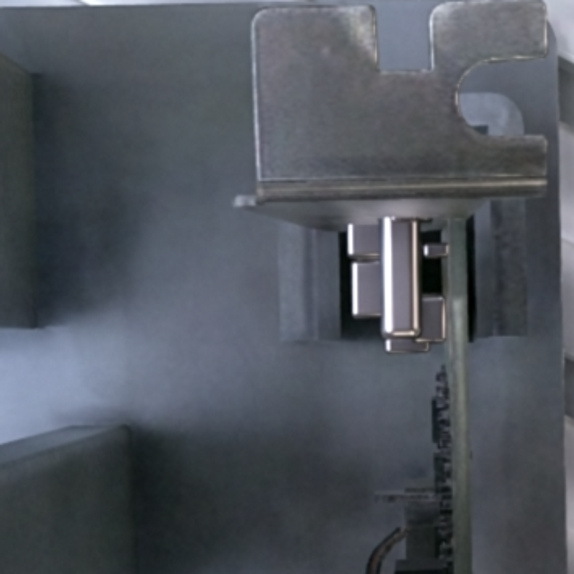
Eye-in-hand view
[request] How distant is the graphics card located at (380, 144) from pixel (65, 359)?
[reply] approximately 5.1 inches
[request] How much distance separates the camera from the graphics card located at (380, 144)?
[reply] approximately 3.8 inches
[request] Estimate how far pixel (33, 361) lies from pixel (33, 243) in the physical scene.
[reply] approximately 0.7 inches
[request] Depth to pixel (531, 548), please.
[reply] approximately 8.4 inches
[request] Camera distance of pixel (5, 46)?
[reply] approximately 8.7 inches
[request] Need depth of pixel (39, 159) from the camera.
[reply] approximately 8.6 inches
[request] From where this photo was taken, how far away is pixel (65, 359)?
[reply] approximately 8.6 inches
